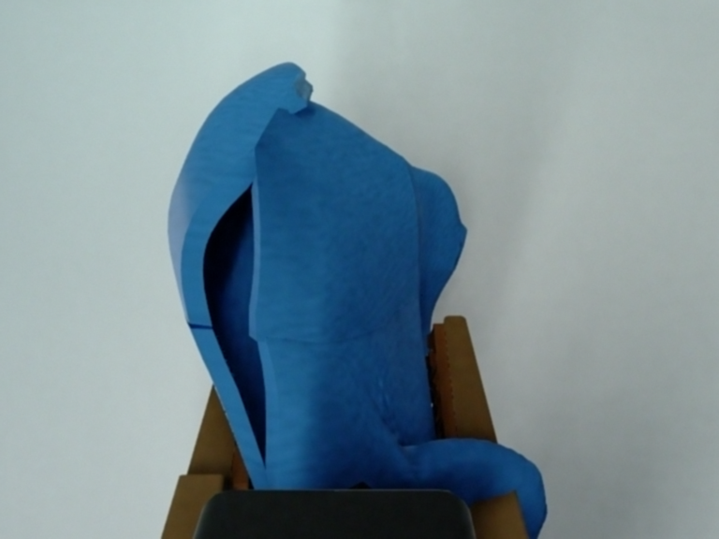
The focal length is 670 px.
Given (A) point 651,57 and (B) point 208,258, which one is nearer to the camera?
(B) point 208,258

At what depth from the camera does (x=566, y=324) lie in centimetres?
20.4

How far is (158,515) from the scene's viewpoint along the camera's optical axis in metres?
0.23

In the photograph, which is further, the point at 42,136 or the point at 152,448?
the point at 152,448

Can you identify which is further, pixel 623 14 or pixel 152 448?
pixel 152 448

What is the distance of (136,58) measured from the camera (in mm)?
186

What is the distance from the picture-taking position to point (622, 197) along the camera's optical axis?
191 mm

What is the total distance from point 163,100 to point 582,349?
5.73 inches

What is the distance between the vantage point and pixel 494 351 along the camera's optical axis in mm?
208

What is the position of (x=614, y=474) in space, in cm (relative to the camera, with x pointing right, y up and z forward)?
(8.4, -6.8, 22.0)

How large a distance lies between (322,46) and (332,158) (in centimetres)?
9.2

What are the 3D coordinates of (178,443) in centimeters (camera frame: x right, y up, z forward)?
(-6.1, -5.8, 22.4)

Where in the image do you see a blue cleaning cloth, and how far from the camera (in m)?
[276,265], 0.091 m

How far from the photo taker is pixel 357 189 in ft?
0.34

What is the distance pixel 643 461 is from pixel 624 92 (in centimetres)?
11.8

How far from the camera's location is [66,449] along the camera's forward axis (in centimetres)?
22.7

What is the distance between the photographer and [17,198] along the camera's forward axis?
0.658 feet

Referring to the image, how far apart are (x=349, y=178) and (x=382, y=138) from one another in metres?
0.09
